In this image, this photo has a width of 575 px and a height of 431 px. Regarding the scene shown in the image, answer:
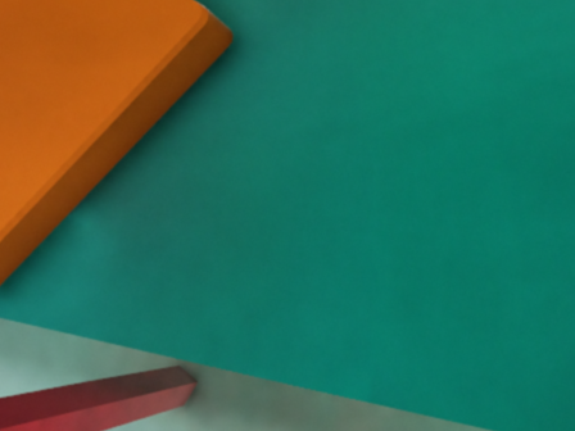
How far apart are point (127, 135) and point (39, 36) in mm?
34

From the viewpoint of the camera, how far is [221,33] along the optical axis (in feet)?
0.589

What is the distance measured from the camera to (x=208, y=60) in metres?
0.183

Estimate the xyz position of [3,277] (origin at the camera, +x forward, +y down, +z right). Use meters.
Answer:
(0.196, 0.015, -0.070)

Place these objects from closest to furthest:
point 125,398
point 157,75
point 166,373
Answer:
point 157,75 < point 125,398 < point 166,373

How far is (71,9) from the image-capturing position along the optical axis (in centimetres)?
18.9

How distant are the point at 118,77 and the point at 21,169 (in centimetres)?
3.2

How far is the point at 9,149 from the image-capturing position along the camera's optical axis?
18.8 cm

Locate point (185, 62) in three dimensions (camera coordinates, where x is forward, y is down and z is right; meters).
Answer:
(0.179, -0.035, -0.023)

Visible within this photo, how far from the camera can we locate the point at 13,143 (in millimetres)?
188

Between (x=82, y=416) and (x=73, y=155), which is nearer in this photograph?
(x=73, y=155)

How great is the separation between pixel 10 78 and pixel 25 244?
4.0cm

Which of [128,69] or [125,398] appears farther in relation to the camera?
[125,398]

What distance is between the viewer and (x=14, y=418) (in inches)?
24.97

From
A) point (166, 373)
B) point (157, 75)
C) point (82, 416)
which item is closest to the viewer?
point (157, 75)

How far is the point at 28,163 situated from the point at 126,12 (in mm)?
42

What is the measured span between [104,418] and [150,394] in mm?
93

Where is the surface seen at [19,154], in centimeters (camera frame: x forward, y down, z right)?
(18.6, -1.4, -6.3)

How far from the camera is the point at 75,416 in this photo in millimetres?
701

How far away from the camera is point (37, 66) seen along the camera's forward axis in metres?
0.190

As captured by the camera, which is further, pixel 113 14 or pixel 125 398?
pixel 125 398

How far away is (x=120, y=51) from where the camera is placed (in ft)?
0.591
